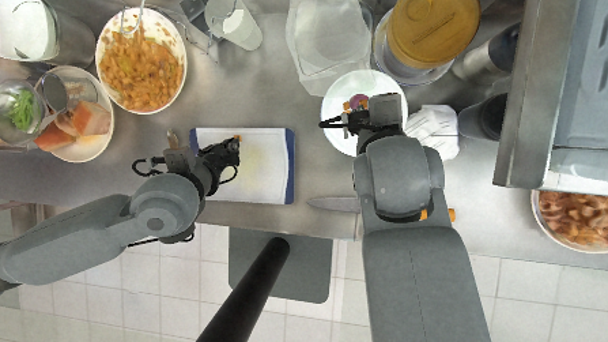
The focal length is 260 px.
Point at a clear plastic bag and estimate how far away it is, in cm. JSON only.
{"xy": [331, 61], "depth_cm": 55.6}
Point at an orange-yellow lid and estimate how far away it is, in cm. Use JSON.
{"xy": [414, 27], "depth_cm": 44.9}
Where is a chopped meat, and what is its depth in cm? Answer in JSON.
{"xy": [581, 230], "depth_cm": 56.2}
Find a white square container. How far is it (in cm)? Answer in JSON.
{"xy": [23, 36], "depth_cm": 66.4}
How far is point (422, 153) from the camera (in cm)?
27.1
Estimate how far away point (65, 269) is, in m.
0.38
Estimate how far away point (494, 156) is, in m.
0.61
